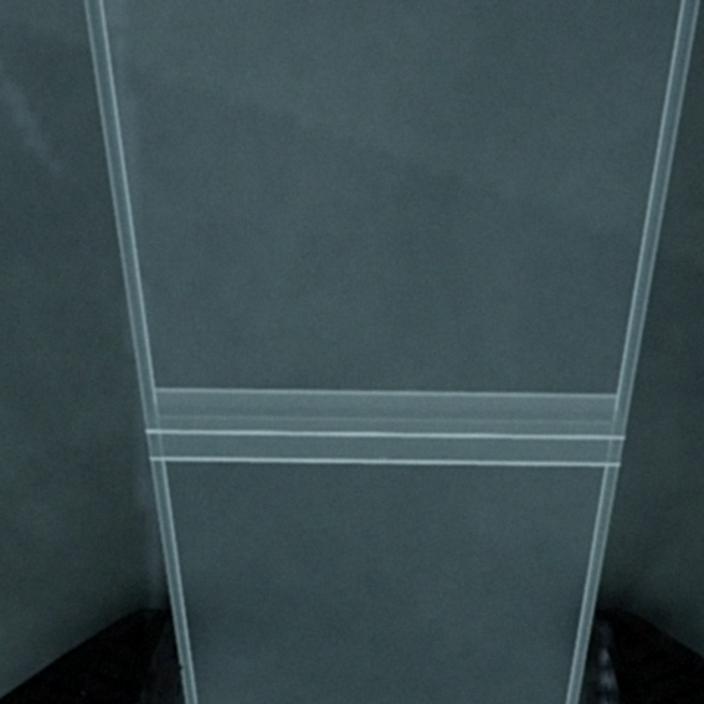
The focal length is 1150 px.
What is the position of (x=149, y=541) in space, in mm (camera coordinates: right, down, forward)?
(-23, 21, 130)

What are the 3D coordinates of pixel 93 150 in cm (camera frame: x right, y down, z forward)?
(-2.3, -1.8, 10.3)

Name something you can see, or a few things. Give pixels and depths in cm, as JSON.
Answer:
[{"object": "clear long divider", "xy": [426, 124], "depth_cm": 9.7}]

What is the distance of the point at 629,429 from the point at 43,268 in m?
0.061

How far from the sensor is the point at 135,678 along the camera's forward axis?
0.119 metres

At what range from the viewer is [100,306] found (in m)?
0.112

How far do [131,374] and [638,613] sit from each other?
0.066m

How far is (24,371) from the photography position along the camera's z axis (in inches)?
4.60

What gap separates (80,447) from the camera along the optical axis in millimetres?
122

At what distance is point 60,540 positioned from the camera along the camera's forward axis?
13.0cm

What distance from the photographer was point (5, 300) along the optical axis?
0.369ft

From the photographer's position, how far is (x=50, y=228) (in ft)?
0.354

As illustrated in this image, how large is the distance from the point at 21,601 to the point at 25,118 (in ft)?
0.201

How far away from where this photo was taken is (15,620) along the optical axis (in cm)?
13.8
